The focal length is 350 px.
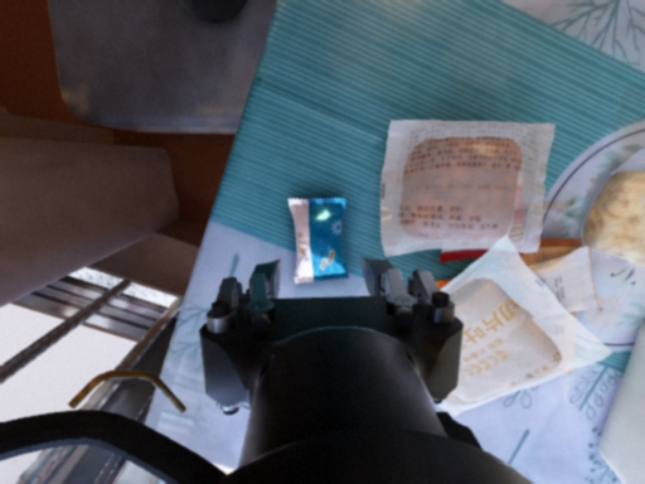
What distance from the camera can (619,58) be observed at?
267 millimetres

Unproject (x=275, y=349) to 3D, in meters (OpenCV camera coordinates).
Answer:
(-0.013, 0.030, 0.098)

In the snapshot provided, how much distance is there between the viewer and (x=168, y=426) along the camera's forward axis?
32.7 centimetres

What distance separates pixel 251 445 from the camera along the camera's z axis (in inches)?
2.70

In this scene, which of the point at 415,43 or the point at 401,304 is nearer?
the point at 401,304

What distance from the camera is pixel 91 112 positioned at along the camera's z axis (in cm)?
63.9

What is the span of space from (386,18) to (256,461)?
28.8cm

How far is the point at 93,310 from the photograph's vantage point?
24.00 inches

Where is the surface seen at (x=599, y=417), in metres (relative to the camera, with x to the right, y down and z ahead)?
(0.275, 0.175, 0.345)

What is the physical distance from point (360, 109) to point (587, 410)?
14.28 inches

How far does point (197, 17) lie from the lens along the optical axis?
60.0 cm

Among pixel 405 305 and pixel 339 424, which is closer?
pixel 339 424

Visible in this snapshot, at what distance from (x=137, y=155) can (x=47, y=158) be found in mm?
263

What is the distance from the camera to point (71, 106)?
637mm

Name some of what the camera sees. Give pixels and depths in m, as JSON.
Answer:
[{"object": "small blue snack packet", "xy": [318, 248], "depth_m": 0.273}]

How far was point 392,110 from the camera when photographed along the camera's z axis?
10.59 inches

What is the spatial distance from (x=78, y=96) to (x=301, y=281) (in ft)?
2.040

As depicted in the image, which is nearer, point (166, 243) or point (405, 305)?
point (405, 305)
